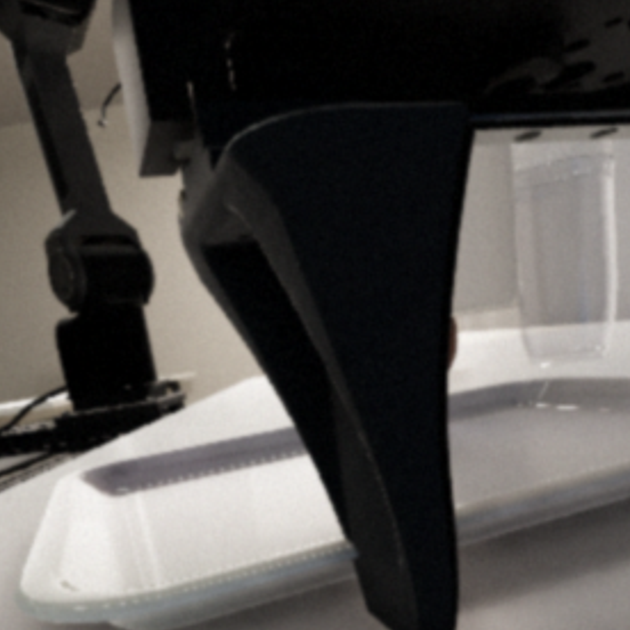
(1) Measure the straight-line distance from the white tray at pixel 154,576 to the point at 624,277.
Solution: 1386 mm
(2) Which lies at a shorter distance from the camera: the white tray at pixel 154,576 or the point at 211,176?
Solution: the point at 211,176
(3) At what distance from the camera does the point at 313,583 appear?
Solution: 107 mm
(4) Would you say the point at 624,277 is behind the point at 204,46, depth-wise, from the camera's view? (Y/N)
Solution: Y
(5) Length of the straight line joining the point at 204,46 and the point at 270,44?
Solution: 12 mm
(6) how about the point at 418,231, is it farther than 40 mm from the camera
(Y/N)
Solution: Y
